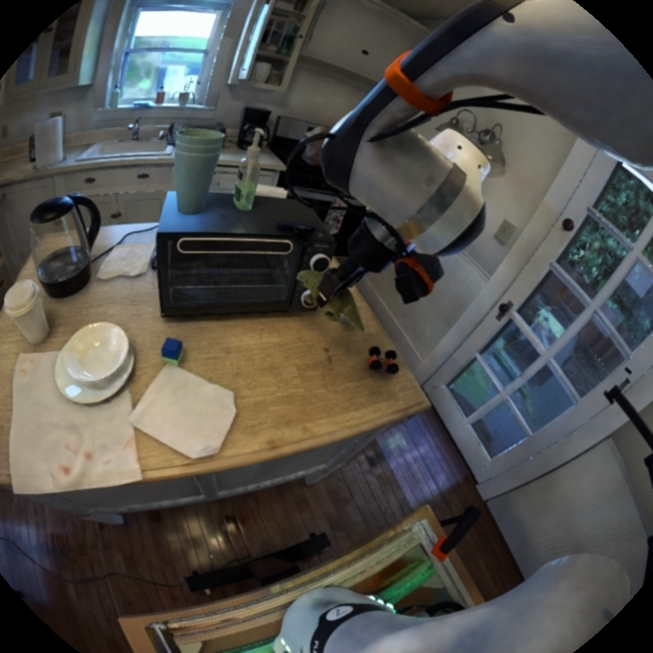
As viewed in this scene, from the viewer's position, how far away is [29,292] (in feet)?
1.04

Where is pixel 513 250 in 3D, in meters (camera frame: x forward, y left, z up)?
(1.214, -0.975, 0.398)

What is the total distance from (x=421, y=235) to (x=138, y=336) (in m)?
0.54

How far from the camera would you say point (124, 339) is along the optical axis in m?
0.43

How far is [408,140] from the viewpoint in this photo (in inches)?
8.05

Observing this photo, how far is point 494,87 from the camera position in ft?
0.32

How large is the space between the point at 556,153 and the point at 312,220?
135.5 centimetres

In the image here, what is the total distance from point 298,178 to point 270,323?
1383 mm

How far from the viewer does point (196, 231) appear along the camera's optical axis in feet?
1.45

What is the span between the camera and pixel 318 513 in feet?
3.72

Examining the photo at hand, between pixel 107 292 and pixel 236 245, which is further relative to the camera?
pixel 107 292

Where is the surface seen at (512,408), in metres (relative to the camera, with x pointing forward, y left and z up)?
(1.276, -1.024, -0.452)

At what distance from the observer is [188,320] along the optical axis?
1.847ft

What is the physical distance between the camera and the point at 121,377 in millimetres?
405

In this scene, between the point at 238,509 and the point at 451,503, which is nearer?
the point at 238,509

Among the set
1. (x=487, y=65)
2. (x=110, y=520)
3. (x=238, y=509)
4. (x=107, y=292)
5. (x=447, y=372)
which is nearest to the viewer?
(x=487, y=65)

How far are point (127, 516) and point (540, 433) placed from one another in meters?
2.02
